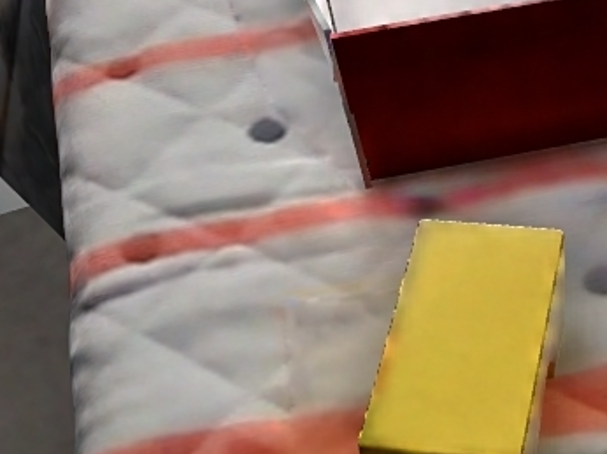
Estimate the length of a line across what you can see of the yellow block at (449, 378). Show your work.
Actual size ≈ 3.1 cm
Endpoints: (379, 366), (543, 396)
Apparent size = √((543 − 379)² + (396 − 366)²) = 167 px
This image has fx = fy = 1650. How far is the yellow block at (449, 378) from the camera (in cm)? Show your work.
Distance from the camera = focal length × actual size ÷ apparent size = 1650 × 3.1 ÷ 167 = 30.6 cm
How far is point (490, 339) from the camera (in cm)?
30.3
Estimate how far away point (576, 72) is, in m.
0.363
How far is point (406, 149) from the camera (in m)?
0.371
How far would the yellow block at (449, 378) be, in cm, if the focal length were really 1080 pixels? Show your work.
Distance from the camera = focal length × actual size ÷ apparent size = 1080 × 3.1 ÷ 167 = 20.0 cm
